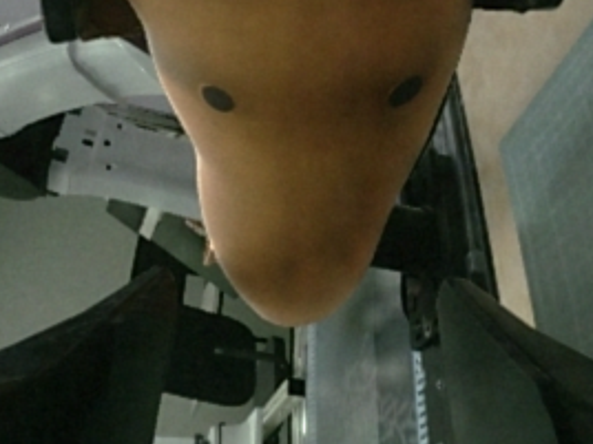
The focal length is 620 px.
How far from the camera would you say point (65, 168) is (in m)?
0.429

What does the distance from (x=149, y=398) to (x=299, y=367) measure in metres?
0.909

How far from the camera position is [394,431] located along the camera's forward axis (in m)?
0.607

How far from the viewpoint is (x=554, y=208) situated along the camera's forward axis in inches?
16.09

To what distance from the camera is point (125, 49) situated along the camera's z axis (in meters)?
0.283

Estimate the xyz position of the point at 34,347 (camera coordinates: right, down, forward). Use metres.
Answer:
(-0.042, 0.020, 0.091)

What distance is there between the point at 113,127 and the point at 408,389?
376 millimetres

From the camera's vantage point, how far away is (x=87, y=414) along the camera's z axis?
0.300ft

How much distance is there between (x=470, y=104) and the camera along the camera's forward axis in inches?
22.77

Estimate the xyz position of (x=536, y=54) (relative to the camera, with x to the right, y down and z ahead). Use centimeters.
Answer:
(19.7, -13.8, 46.7)

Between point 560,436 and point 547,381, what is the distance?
0.034 ft

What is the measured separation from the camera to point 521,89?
1.592ft

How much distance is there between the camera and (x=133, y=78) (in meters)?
0.310

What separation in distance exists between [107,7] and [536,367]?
0.269 feet

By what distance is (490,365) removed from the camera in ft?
0.342

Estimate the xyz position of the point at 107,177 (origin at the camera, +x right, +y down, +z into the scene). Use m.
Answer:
(-0.142, -0.032, 0.445)
